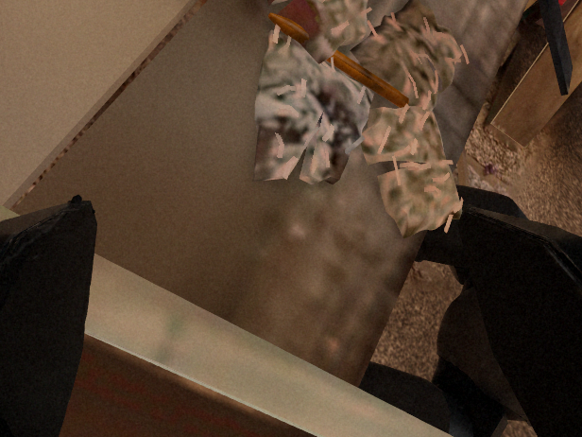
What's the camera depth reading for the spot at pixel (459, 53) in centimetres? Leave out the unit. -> 32.6
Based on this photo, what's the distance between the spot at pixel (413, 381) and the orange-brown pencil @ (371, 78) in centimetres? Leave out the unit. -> 30.9
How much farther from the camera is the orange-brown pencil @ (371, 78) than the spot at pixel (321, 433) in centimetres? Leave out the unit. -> 13.7
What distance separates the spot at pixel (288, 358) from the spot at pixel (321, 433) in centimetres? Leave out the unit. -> 2.6
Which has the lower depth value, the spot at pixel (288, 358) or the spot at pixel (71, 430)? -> spot at pixel (288, 358)
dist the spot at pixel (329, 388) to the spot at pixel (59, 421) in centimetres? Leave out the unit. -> 9.4
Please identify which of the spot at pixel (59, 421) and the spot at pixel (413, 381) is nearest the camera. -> spot at pixel (59, 421)
